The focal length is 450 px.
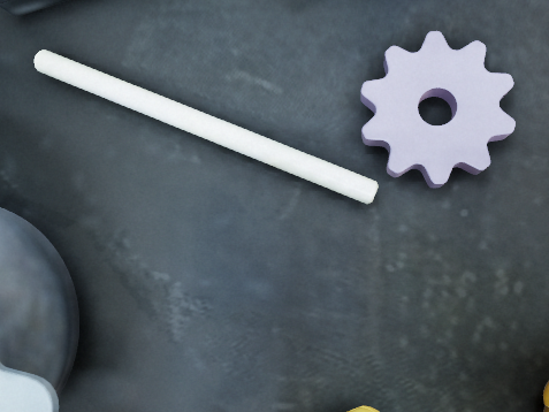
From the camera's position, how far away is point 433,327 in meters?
0.16

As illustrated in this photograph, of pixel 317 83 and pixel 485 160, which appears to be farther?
pixel 317 83

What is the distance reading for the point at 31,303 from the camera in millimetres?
146

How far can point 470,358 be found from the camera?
0.15m

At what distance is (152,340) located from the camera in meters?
0.17

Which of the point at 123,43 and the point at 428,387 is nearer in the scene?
the point at 428,387

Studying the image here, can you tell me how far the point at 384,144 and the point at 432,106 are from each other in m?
0.02

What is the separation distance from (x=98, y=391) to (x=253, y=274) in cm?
7.5

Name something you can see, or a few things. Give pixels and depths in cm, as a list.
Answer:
- purple toy gear [427,78]: 15.7 cm
- white rod [337,178]: 15.9 cm

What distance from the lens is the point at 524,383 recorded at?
0.15 m

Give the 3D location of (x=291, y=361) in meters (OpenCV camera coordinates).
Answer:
(0.007, 0.057, 0.164)

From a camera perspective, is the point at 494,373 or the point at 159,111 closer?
the point at 494,373

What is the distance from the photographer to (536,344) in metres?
0.15

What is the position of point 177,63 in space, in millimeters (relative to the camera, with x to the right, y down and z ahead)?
(-37, -55, 185)

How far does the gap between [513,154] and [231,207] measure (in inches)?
4.13

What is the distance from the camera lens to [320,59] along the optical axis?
0.17 metres

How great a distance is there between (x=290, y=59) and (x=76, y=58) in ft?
0.28

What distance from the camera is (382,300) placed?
0.16 m
